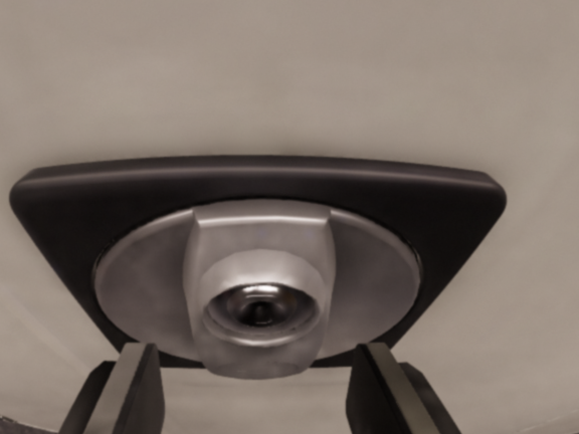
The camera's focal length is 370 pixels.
Question: How long would a straight line from point (284, 431) to point (327, 309) be? Use millimeters. Say it as you would aloud.
Answer: Two hundred forty-two millimetres.

Question: how much further is point (0, 293) than point (404, 125) from the cam
Use millimeters. Say it as you would aloud.
Answer: Twenty-six millimetres.

Question: How far is point (560, 213) from where the picture was taken? Use millimeters. Say it as you would aloud.
Answer: Sixty-nine millimetres.

